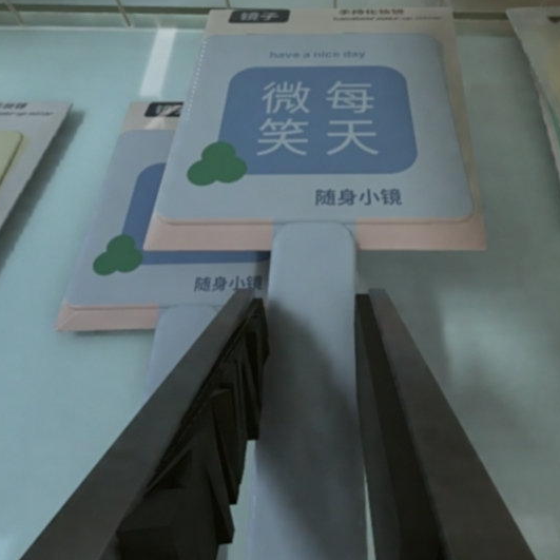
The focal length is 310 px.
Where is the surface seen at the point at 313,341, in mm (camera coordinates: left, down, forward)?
(-9, 14, 69)

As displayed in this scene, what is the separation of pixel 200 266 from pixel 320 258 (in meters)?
0.056

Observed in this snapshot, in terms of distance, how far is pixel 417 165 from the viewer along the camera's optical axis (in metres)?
0.084

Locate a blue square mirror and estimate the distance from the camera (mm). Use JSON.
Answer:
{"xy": [377, 117], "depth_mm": 94}

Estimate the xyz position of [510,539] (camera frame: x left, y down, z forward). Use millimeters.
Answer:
(-18, 20, 21)

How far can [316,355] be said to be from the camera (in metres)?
0.067

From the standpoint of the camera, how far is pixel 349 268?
0.074 metres

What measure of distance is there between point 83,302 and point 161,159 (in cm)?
6.6

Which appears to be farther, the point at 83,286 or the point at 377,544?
the point at 83,286

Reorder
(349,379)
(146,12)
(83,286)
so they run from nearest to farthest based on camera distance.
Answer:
1. (349,379)
2. (83,286)
3. (146,12)

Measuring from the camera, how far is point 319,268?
0.076m

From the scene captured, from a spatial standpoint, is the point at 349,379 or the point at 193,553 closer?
the point at 193,553

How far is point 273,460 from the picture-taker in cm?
6.0

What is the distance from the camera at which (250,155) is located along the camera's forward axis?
9.4 centimetres

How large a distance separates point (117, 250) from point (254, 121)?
0.225 ft

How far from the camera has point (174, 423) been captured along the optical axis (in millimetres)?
36

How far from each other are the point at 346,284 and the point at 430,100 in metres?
0.071

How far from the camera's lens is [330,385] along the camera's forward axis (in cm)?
6.4
